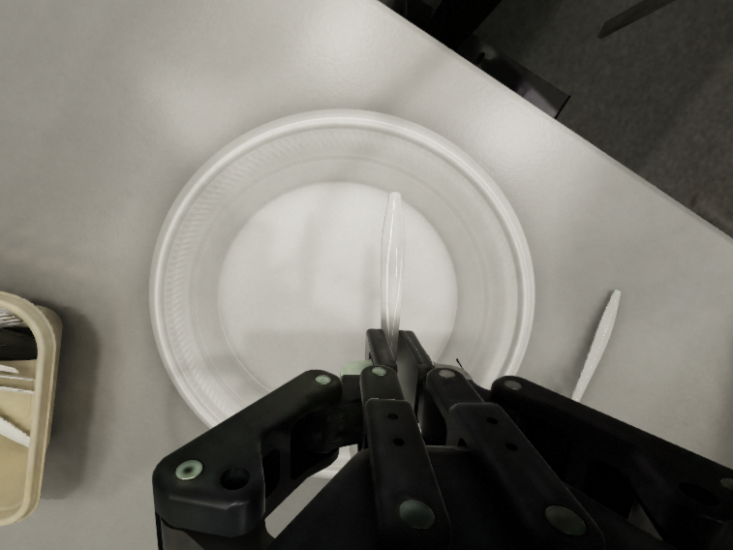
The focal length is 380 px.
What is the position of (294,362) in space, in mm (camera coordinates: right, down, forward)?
(-49, 59, 253)

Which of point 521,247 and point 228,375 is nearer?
point 521,247

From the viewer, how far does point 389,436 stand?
86 millimetres

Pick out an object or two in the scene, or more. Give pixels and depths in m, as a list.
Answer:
- black utensil (24, 339): 0.215 m

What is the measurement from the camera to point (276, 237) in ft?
0.770

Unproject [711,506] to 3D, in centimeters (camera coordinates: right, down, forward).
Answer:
(6.5, 4.5, 8.3)

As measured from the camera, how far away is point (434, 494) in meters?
0.072

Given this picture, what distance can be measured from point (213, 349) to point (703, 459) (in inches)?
8.86

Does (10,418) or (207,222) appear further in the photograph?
(10,418)

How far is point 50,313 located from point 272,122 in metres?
0.183

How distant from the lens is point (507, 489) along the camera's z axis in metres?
0.077

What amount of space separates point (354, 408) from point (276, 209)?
15.0 cm

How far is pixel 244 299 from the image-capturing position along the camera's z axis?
0.790ft

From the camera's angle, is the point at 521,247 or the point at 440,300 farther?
the point at 440,300

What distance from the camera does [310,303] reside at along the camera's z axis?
0.246m

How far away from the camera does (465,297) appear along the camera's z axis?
0.250 metres

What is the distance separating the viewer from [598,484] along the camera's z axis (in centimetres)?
11.2

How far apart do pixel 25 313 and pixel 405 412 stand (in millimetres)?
210
